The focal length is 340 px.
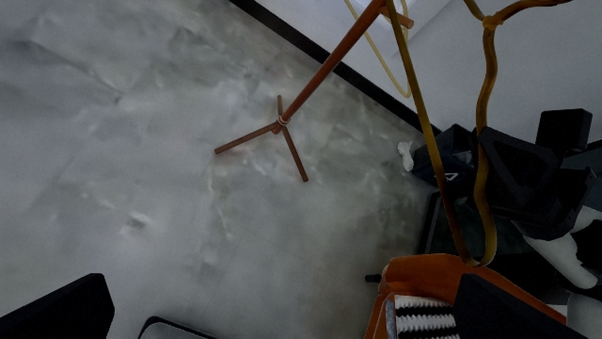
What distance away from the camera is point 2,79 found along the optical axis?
112.9cm

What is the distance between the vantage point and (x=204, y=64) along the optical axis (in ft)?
4.714

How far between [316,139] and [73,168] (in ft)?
3.063

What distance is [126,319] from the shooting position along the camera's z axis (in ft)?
3.498

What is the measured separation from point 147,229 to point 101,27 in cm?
80.3

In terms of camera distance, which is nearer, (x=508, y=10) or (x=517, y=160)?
(x=508, y=10)

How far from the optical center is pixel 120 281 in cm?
109.1

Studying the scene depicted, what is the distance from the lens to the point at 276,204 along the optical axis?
137.5 cm

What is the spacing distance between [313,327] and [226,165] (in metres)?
0.705

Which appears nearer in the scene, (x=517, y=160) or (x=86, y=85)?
(x=517, y=160)

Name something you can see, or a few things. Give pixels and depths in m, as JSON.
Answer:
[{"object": "white crumpled paper", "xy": [406, 156], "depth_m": 1.693}, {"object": "brown wooden coat stand", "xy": [349, 41], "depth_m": 0.832}, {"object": "gold clothes hanger", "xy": [413, 79], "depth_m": 0.391}]

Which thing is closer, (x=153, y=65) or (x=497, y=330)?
(x=497, y=330)

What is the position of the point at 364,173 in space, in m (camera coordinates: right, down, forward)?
(0.298, 0.020, 1.592)

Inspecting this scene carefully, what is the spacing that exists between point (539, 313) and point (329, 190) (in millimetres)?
1432

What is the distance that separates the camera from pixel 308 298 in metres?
1.313

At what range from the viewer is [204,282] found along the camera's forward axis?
1185mm

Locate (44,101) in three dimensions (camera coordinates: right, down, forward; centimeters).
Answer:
(-87.5, -23.3, 115.9)

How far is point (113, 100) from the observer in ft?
4.096
